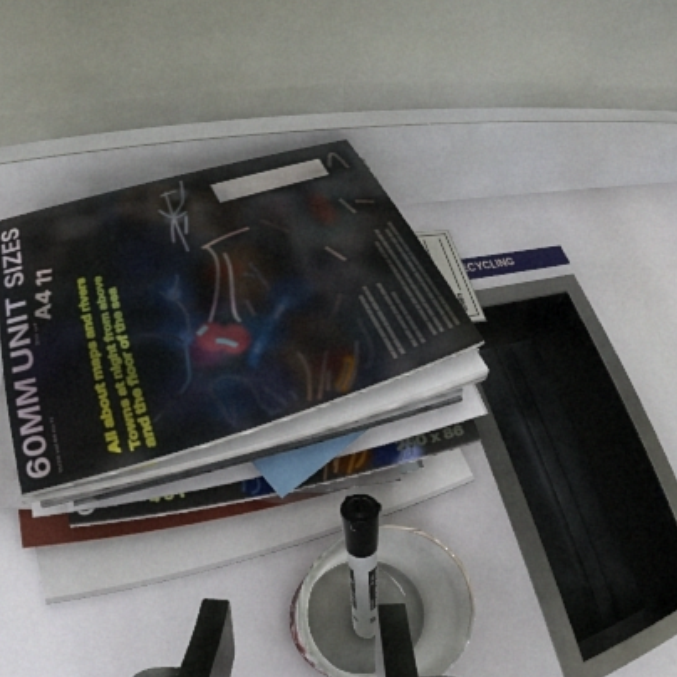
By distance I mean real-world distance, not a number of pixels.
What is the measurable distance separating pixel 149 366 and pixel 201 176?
0.541 feet

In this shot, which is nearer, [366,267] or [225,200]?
[366,267]

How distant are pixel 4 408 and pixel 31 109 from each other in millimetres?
232

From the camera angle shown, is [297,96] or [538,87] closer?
[297,96]

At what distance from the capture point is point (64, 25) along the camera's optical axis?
325 mm

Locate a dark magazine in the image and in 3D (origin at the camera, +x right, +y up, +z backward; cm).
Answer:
[230, 352], at (-6.1, -0.9, -31.6)

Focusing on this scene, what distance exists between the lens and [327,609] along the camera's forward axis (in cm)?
34.2

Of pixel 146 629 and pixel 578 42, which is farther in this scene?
pixel 578 42

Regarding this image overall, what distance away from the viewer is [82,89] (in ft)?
1.23

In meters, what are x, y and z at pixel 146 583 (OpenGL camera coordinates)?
(-0.124, -0.166, -0.339)

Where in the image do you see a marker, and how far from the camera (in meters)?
[364, 625], 0.318 meters

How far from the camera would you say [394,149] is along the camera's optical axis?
0.48m

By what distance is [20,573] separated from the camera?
32.6 centimetres

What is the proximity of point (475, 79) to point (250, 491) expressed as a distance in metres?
0.39

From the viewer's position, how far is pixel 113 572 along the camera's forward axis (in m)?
0.34

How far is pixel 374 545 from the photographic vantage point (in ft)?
0.90

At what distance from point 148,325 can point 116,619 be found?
19.7 centimetres

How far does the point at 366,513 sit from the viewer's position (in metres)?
0.26

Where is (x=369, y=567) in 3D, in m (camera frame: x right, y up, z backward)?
(0.016, -0.121, -0.282)
